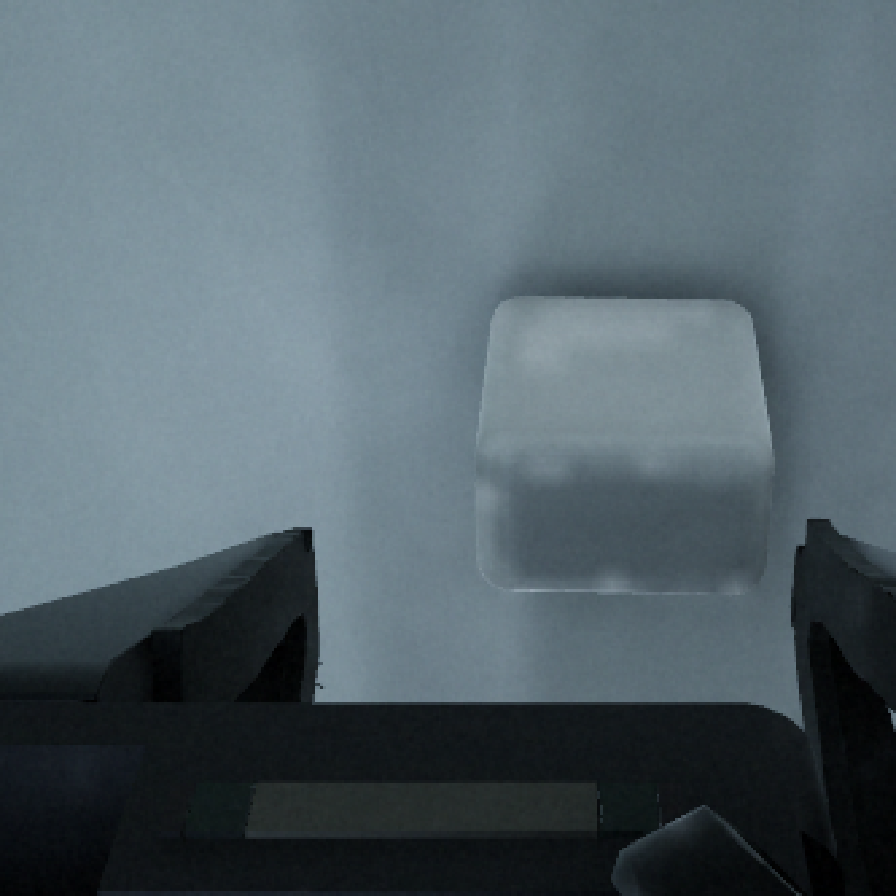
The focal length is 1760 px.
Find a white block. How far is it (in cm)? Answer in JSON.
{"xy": [620, 407], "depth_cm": 20.7}
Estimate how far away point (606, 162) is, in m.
0.226
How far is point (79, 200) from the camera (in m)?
0.231
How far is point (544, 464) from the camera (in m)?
0.201
